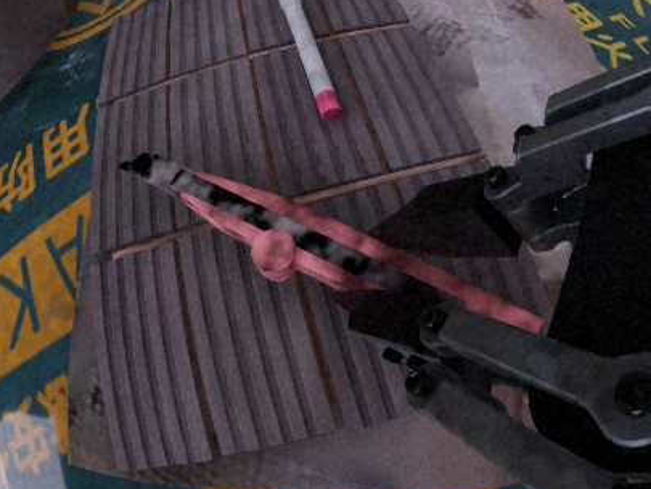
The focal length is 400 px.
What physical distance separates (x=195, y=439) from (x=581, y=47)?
0.324m

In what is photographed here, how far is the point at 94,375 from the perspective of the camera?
6.46 inches

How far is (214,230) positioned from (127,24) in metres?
0.188

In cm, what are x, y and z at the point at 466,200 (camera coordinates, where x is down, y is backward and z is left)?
(-1.1, -9.3, -3.5)

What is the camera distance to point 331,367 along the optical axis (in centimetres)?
14.6

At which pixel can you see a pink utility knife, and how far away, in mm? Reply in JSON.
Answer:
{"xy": [253, 219], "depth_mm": 142}

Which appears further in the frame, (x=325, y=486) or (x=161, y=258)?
(x=161, y=258)

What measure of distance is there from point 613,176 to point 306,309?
0.415 feet

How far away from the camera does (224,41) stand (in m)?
0.213

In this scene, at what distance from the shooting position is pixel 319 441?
0.488 feet

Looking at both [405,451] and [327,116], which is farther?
[327,116]

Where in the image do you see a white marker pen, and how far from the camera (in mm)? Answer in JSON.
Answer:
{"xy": [328, 113], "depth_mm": 179}

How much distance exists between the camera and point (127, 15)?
23.7cm

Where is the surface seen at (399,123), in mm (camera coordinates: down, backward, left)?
(-58, -182, -35)

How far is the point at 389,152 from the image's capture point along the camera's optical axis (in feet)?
0.580

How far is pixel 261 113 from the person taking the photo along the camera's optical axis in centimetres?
19.8

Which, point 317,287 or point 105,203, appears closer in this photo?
point 317,287

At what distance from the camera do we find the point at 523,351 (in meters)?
0.047

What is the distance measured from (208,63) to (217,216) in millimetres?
116
